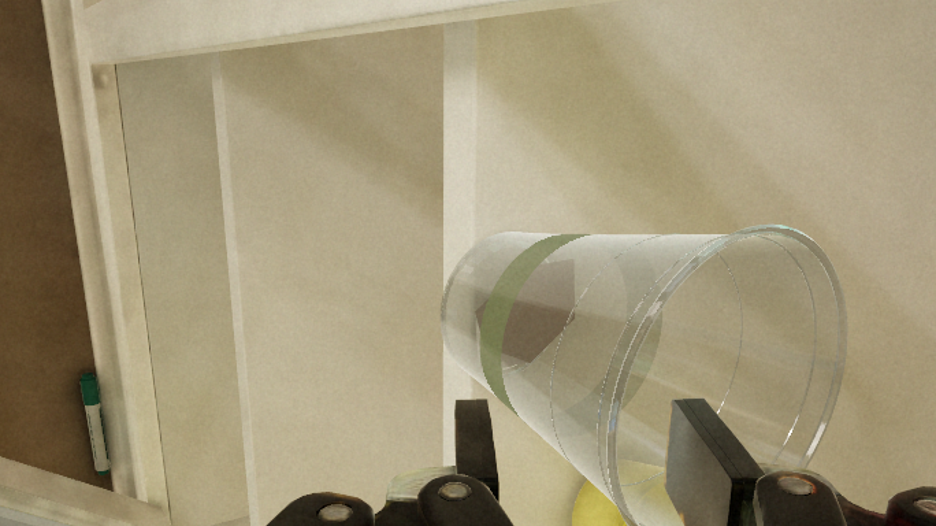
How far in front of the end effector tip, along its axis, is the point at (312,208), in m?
~0.389 metres
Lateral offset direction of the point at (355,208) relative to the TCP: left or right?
Left
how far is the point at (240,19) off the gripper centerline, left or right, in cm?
12.2 centimetres to the left
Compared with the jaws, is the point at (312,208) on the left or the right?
Left
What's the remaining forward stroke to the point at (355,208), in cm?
~40.6 centimetres
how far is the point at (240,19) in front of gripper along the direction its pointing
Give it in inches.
~9.4 inches
